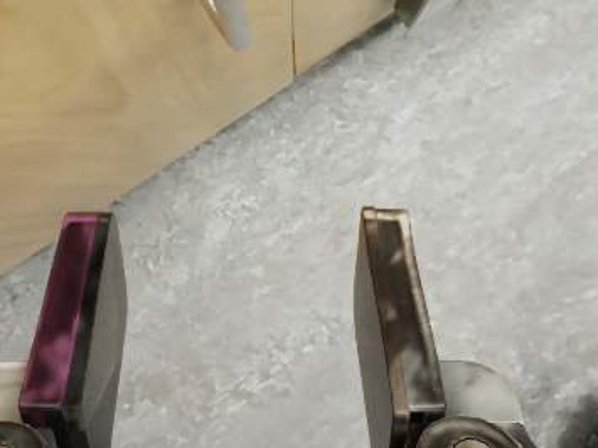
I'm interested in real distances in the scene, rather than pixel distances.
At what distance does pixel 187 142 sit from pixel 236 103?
0.188ft

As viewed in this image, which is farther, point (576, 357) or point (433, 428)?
point (576, 357)

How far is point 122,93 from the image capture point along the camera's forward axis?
391mm

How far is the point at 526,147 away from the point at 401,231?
2.448ft

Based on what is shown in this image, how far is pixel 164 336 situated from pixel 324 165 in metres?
0.220

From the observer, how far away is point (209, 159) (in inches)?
33.11

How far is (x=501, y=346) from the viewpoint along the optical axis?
2.771 ft

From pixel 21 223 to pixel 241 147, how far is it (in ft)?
1.061

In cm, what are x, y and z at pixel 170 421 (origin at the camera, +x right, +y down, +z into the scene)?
(-12.1, 18.7, 84.6)

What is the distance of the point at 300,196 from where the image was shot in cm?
84.2

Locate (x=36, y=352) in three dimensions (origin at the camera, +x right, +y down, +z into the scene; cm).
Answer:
(-3.1, 1.5, 10.6)

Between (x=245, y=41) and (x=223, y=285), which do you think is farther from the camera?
(x=223, y=285)

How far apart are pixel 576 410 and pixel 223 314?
0.339 meters

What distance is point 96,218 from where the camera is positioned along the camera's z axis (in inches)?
4.91

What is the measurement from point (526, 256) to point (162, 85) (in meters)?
0.508

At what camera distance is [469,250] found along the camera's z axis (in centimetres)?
84.3

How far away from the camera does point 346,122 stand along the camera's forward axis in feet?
2.756

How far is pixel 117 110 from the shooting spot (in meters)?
0.416

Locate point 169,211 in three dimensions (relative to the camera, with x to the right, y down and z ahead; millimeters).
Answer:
(-122, -12, 842)

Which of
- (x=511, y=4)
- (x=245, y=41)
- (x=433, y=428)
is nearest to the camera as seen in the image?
(x=433, y=428)

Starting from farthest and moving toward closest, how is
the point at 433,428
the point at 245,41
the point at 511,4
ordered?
the point at 511,4
the point at 245,41
the point at 433,428

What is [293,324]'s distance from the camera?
33.24 inches
